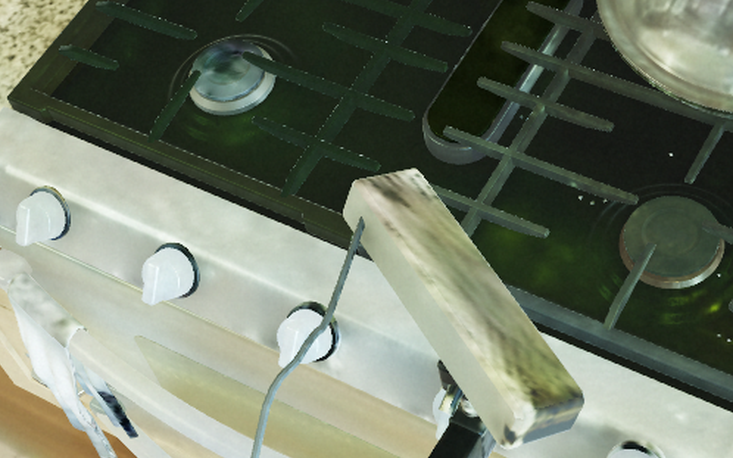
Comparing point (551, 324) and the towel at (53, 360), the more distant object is the towel at (53, 360).
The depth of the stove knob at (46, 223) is 1.32 m.
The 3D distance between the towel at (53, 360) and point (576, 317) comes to 0.51 m.
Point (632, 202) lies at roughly 1.20 m from the camera.
